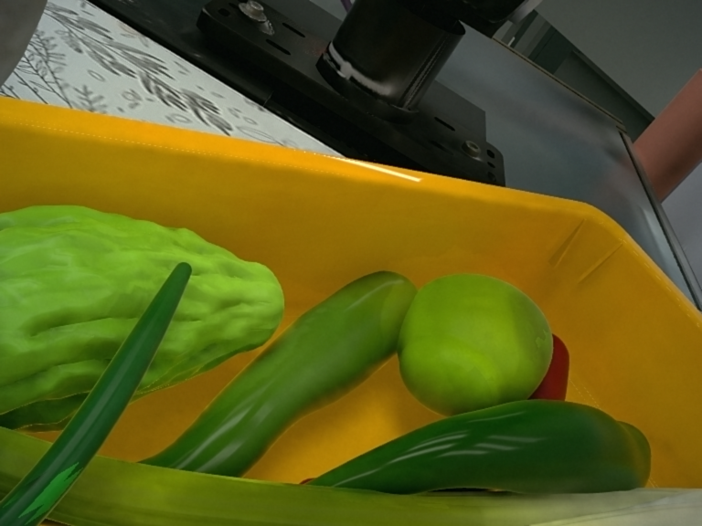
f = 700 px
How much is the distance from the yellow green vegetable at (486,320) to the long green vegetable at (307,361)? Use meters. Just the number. 0.063
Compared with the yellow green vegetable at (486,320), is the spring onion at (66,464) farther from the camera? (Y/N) N.
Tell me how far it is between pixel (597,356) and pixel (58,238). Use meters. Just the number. 0.244
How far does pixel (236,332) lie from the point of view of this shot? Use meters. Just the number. 0.187
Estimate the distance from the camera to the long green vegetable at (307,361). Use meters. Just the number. 0.202
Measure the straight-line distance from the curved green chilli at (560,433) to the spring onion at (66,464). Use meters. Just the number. 0.139
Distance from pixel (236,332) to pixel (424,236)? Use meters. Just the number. 0.098
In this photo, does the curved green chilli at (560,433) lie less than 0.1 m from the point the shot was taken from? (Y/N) N.
